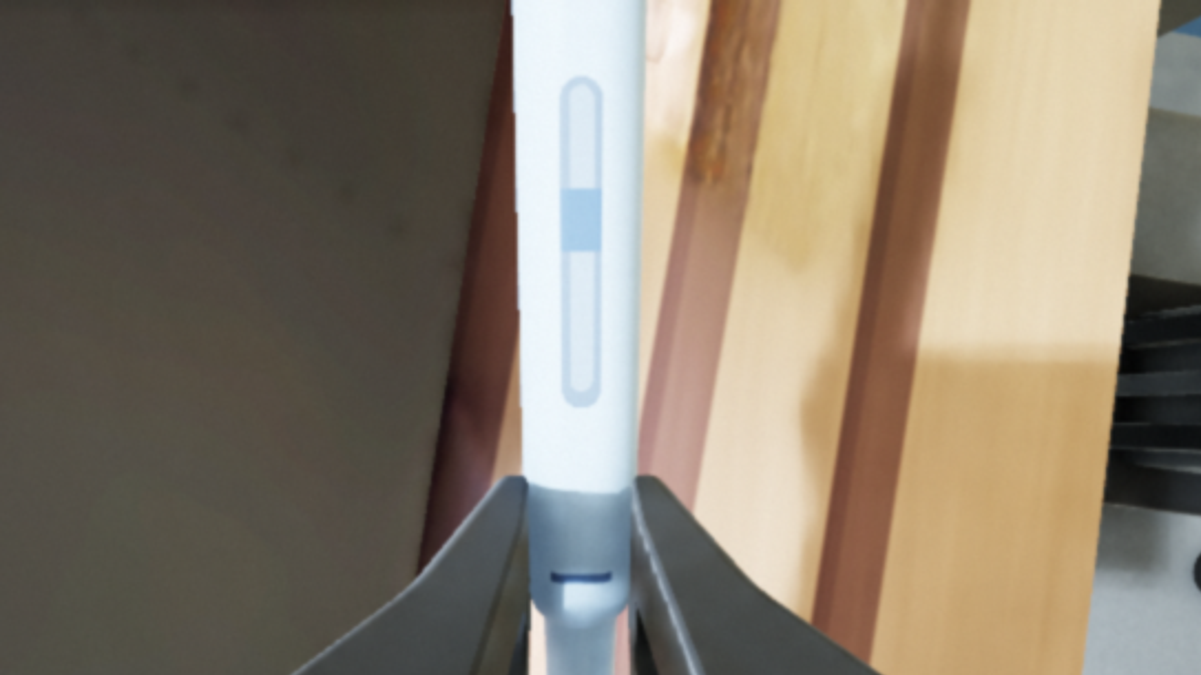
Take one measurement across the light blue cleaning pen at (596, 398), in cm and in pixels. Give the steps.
True span ≈ 1.2 cm
Opposite edges: (522, 398), (638, 398)
Apparent span = 638 − 522 = 116 px
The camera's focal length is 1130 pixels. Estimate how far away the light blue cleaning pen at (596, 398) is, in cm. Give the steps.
Depth = focal length × true span ÷ apparent span = 1130 × 1.2 ÷ 116 = 11.7 cm
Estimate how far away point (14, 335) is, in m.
0.147
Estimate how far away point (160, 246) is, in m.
0.158
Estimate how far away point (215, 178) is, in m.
0.162
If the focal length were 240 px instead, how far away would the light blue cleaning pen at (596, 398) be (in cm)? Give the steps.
Depth = focal length × true span ÷ apparent span = 240 × 1.2 ÷ 116 = 2.5 cm
